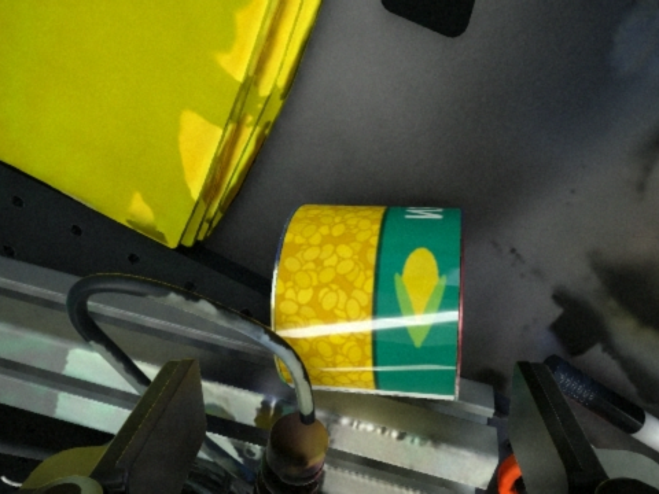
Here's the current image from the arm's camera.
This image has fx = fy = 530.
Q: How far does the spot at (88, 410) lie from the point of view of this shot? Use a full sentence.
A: From where the picture was taken, the spot at (88, 410) is about 207 millimetres away.
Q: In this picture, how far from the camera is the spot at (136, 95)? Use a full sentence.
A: The spot at (136, 95) has a depth from the camera of 186 millimetres.
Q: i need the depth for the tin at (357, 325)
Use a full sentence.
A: Seen from the camera, the tin at (357, 325) lies at a depth of 151 millimetres.
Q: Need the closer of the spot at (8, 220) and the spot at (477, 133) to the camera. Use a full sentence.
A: In the depth comparison of the spot at (8, 220) and the spot at (477, 133), the closer one is the spot at (477, 133).
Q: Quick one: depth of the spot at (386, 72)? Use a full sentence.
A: Seen from the camera, the spot at (386, 72) lies at a depth of 181 millimetres.
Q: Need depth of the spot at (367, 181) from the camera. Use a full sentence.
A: The photo places the spot at (367, 181) at a depth of 199 millimetres.
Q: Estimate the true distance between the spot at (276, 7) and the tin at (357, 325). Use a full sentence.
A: The vector from the spot at (276, 7) to the tin at (357, 325) has a length of 103 millimetres.
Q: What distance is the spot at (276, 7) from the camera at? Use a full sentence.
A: The distance from the camera to the spot at (276, 7) comes out to 169 millimetres.
